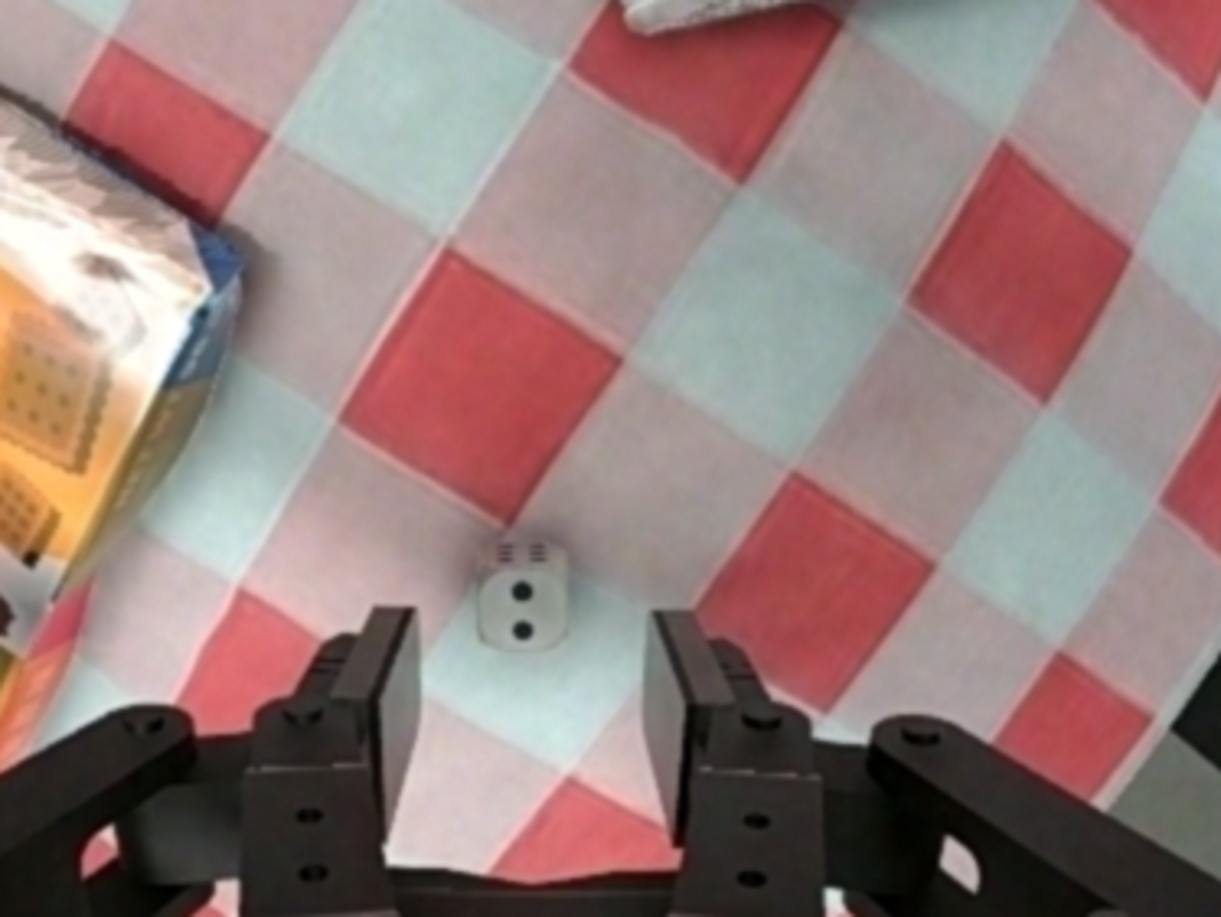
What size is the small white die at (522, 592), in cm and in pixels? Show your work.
Actual size ≈ 2.2 cm
Edge pixels: (522, 541), (522, 651)
Size in the image = 651 − 541 = 110 px
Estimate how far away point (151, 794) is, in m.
0.10
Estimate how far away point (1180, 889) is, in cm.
6.6
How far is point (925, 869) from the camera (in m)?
0.10
